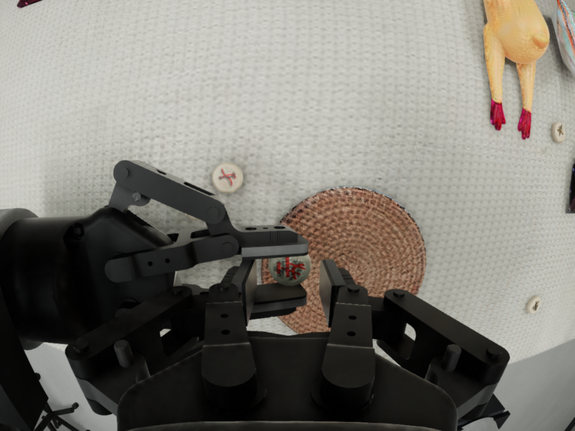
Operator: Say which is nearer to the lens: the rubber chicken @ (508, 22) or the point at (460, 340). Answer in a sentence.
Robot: The point at (460, 340) is nearer the lens.
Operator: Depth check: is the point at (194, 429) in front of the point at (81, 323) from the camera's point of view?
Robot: yep
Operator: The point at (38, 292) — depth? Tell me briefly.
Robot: Somewhere near 9.0cm.
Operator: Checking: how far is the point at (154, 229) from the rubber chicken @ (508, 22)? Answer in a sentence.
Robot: My estimate is 33.2cm.
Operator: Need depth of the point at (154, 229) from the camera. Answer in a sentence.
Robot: The point at (154, 229) sits about 13.8cm away.
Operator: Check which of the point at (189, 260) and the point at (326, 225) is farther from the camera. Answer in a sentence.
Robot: The point at (326, 225) is more distant.
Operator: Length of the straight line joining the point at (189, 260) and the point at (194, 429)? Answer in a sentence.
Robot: I get 11.2cm.
